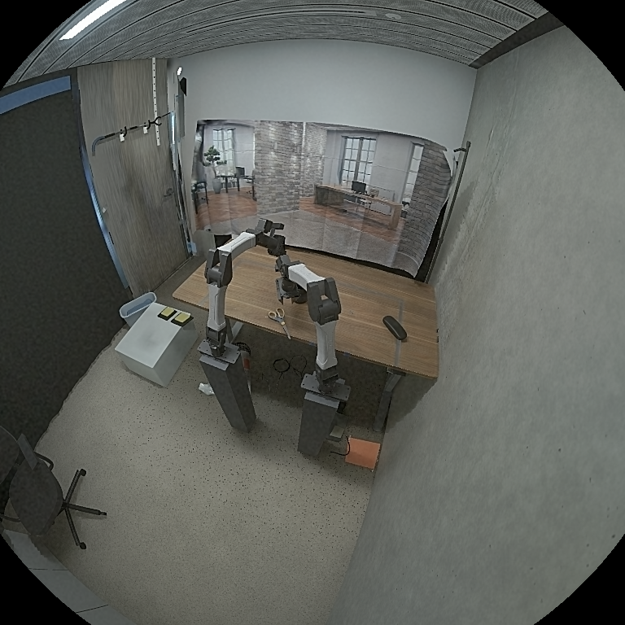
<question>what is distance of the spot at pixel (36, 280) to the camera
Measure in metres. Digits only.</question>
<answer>1.13</answer>
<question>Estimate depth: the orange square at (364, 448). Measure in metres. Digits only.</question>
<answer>1.67</answer>
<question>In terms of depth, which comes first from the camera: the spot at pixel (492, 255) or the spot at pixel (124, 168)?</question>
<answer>spot at pixel (492, 255)</answer>
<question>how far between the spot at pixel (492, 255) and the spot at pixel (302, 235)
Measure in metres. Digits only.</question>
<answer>1.14</answer>
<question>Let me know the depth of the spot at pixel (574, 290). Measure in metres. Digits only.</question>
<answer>0.37</answer>
